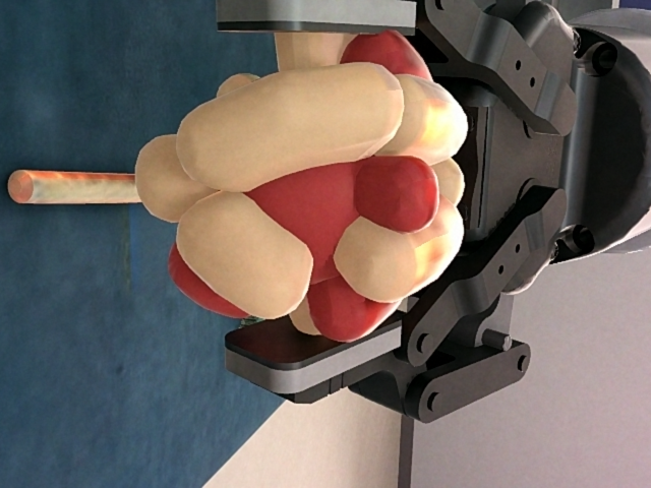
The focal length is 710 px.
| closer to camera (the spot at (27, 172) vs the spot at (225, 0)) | spot at (225, 0) |
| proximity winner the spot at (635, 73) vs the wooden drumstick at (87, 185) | spot at (635, 73) |
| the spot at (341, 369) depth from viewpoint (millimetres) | 153 |
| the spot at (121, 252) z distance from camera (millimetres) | 394 |
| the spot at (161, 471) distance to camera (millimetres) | 459 |
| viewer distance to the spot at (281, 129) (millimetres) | 119 |
